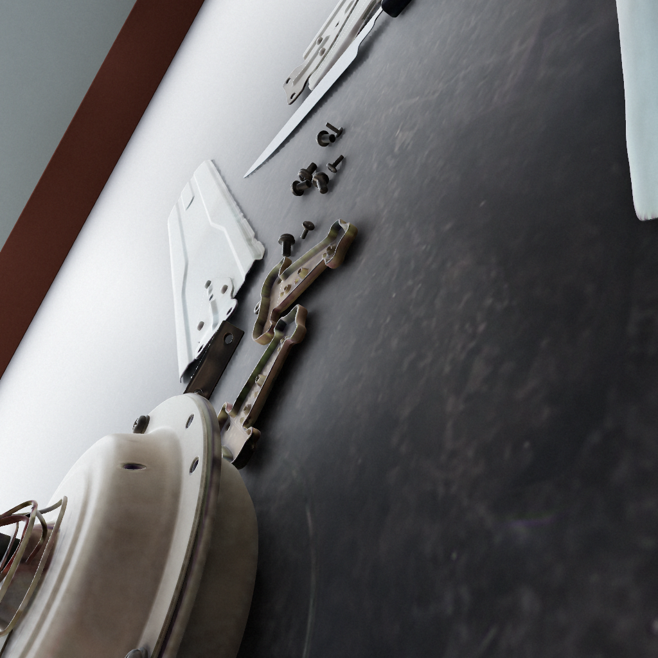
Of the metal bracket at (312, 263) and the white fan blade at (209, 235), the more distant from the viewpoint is the white fan blade.
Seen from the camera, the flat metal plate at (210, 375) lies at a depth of 46 cm.
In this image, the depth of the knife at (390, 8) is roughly 49 cm.
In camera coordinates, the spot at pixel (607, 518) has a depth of 17 cm.
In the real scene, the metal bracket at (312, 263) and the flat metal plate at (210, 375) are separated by 12 cm, point to point.
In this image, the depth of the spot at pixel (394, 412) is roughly 27 cm.
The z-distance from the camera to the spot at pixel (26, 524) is 28 cm.
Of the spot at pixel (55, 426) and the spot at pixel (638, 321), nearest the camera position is the spot at pixel (638, 321).
